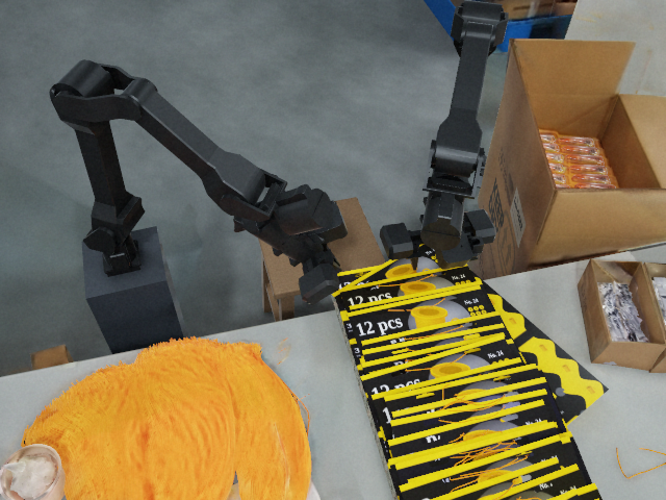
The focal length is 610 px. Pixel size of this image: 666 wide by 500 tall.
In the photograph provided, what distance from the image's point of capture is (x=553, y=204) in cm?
113.9

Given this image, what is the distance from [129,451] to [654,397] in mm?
795

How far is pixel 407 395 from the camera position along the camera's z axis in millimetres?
857

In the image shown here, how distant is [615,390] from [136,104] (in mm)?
832

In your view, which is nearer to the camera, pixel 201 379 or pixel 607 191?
pixel 201 379

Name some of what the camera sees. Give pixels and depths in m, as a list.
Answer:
- small cardboard box (630, 275): 1.066 m

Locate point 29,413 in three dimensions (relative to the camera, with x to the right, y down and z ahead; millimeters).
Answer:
(-459, 246, 923)

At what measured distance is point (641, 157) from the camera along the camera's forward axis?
4.608 feet

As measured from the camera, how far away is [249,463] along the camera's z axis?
849 mm

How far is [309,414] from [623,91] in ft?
4.470

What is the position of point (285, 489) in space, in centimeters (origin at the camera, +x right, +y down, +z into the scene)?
(-6.3, 32.0, 81.7)

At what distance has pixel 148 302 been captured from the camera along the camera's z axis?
1126mm

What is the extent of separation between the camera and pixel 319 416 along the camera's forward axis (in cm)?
92.8

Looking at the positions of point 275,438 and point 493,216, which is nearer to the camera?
point 275,438

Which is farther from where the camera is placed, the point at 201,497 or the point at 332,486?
the point at 332,486

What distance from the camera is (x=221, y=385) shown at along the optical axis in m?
0.905

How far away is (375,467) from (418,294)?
286mm

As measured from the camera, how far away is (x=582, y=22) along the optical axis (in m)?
1.843
